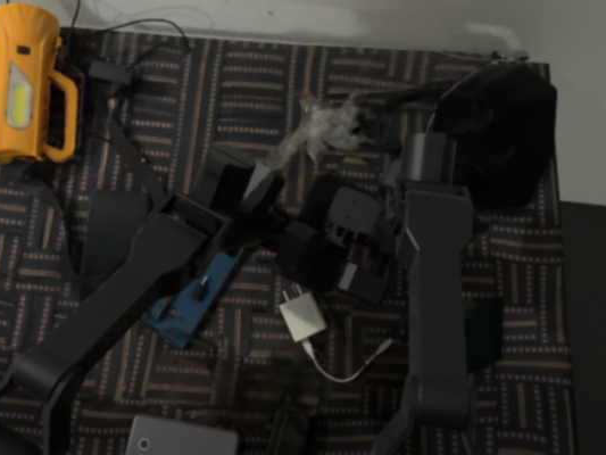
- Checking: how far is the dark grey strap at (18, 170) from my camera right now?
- That's 80.5 centimetres.
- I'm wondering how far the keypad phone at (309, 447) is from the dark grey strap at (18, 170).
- About 56.0 centimetres apart.
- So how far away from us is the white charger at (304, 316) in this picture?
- Somewhere near 77.9 centimetres.
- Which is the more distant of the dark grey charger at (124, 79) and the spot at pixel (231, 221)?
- The dark grey charger at (124, 79).
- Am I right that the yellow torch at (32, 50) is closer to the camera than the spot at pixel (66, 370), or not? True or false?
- false
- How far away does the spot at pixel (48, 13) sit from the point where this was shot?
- Estimated at 82.2 centimetres.
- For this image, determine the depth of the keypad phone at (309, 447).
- 74.9 centimetres, roughly.
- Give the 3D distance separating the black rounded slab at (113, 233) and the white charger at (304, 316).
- Roughly 30.0 centimetres in a straight line.
